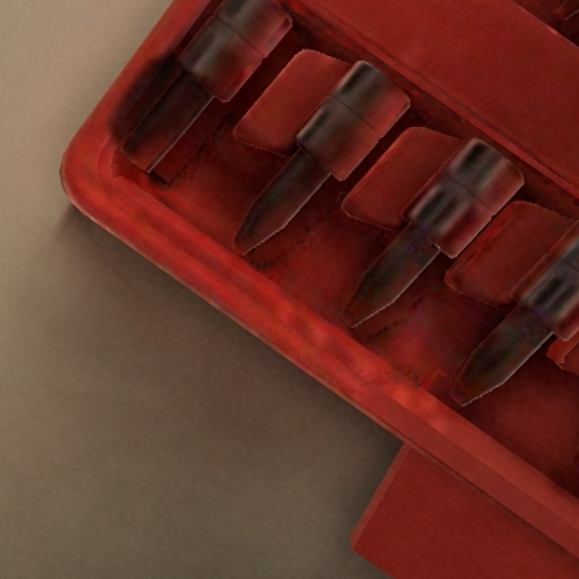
- depth reading for the spot at pixel [372, 514]: 132 millimeters
- the spot at pixel [505, 299] camera depth: 128 millimeters
- the spot at pixel [163, 225] camera range: 120 millimeters
- sensor-to-spot at pixel [457, 281] distance: 127 millimeters
- the spot at pixel [293, 226] observed depth: 131 millimeters
- the spot at pixel [457, 281] to the spot at pixel [293, 226] dist: 31 millimeters
- the spot at pixel [454, 415] depth from viewpoint: 136 millimeters
